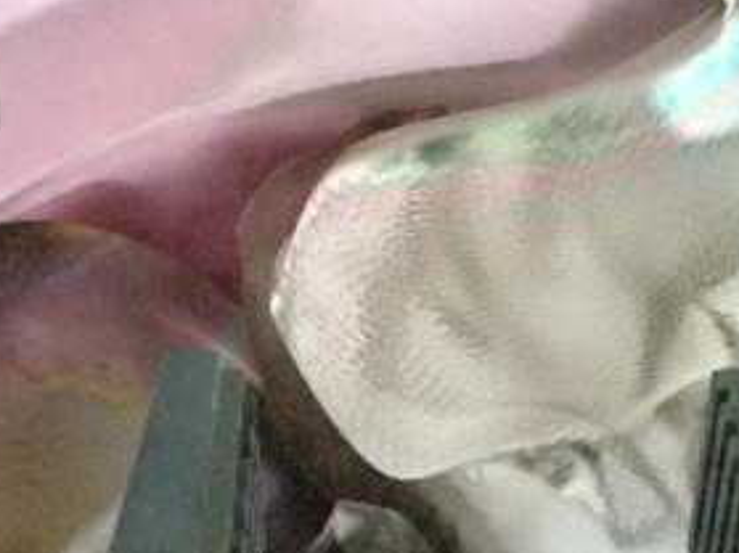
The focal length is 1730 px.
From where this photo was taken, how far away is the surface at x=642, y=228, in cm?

about 26.7cm

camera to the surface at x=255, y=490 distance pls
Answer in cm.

about 14.9cm

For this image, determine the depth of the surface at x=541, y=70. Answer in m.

about 0.310m

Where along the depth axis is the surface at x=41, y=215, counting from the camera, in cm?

about 41.3cm

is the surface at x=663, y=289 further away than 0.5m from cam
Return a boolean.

false

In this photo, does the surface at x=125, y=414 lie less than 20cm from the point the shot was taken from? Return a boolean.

false

